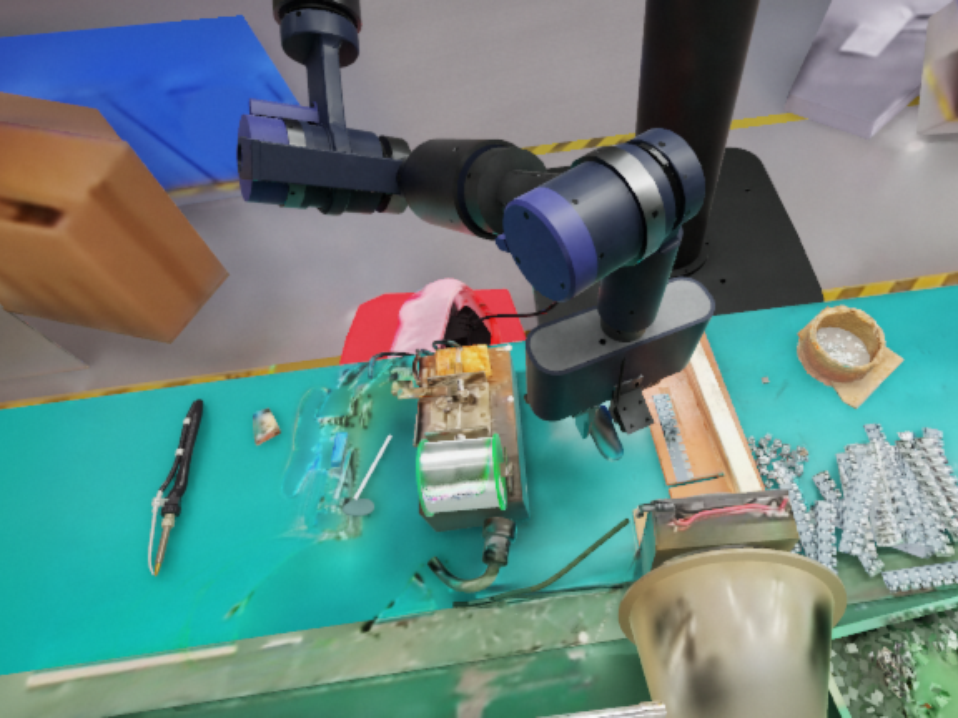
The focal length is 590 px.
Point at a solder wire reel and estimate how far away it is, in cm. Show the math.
Position in the image: (474, 466)
Endpoints: (417, 478), (500, 471)
Apparent span = √((500 - 417)² + (478 - 471)²) = 83 px
Actual span ≈ 7.1 cm
Depth = focal length · actual span / apparent span = 590 · 7.1 / 83 = 50.5 cm
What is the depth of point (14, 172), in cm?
162.5
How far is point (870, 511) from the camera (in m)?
0.600
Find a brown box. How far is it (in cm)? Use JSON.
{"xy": [65, 240], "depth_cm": 151.2}
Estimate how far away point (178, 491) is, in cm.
63.8
